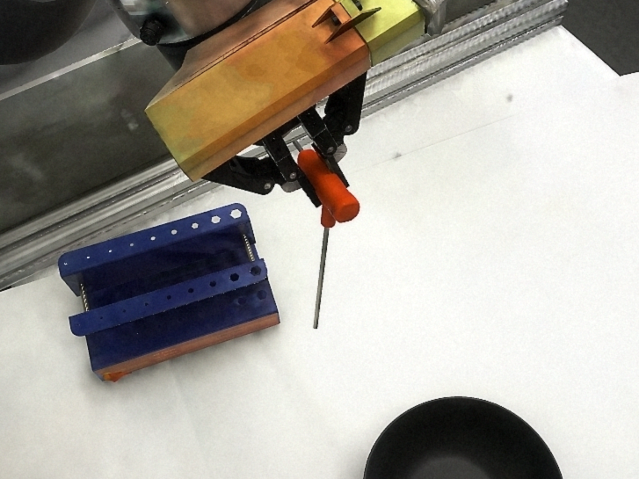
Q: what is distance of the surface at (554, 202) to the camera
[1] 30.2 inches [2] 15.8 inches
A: 1
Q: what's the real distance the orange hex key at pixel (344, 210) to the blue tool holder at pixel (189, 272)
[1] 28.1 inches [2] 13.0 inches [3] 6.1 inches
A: 2
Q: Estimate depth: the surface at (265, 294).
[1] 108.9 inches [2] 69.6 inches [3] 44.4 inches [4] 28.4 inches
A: 4
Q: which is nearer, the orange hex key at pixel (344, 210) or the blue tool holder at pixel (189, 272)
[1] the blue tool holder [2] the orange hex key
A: 2
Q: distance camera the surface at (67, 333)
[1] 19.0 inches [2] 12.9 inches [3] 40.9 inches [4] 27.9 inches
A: 4
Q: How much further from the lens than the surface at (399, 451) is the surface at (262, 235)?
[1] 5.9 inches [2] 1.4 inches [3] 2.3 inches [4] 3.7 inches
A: 1
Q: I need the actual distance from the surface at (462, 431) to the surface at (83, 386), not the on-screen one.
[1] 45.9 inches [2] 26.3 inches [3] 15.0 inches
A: 3
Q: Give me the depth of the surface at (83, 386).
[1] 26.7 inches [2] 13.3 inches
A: 1
